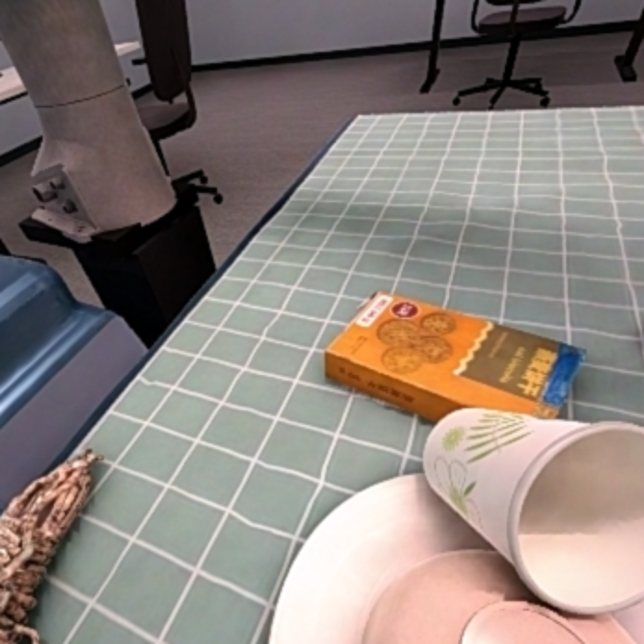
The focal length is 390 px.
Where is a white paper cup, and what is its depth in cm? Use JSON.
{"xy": [587, 522], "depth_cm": 17.7}
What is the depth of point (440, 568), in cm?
17.2
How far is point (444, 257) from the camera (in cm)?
40.6
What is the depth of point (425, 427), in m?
0.274
